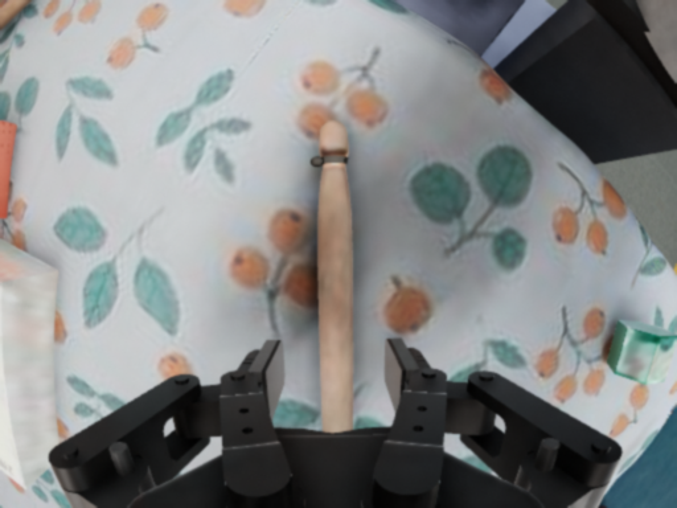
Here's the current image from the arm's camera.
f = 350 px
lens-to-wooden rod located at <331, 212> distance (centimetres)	15.4
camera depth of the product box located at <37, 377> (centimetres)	15.7
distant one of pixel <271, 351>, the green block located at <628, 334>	green block located at <628, 334>
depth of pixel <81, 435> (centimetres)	6.1
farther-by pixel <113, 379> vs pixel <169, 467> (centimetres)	9.7
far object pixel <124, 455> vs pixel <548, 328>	pixel <548, 328>
